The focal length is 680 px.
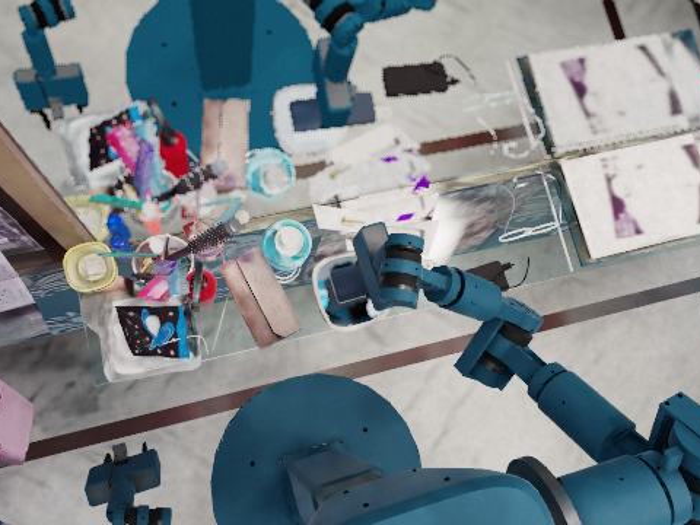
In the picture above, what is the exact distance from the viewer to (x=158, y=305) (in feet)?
4.09

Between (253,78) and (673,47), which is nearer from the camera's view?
(253,78)

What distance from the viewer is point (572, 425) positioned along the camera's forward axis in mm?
1049

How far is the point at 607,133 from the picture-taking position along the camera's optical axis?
4.625 feet

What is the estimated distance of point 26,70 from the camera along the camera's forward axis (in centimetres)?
63.8

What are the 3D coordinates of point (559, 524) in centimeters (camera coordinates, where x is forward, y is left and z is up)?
(80.2, -24.2, -30.3)

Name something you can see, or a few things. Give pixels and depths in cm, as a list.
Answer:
- black blue packet (137,324): 122.5 cm
- pinkish beige container (274,320): 130.3 cm
- white printed booklet (601,223): 146.1 cm
- black power bank (487,273): 140.5 cm
- pale yellow bowl (96,267): 123.9 cm
- round black hair brush (207,239): 119.2 cm

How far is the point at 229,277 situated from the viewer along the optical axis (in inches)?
51.74

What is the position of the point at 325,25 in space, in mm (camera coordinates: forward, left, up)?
(701, 25, 243)

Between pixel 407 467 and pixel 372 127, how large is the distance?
109.3 cm

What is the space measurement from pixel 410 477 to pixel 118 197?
0.60 meters

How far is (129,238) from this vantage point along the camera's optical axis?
1.28 metres

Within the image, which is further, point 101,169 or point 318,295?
point 318,295

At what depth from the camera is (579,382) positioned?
3.552 ft

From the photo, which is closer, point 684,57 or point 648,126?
point 684,57

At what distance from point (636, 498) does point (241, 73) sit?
2.237ft

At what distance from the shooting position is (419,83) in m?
0.91

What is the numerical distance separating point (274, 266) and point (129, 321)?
29.2 centimetres
